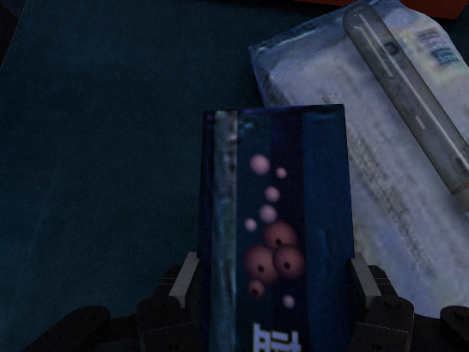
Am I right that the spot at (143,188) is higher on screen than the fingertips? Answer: Yes
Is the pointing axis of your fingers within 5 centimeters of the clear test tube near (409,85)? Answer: No
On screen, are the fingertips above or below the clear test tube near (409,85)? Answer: Below
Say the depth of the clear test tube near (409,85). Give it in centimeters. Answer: 23.5 centimeters
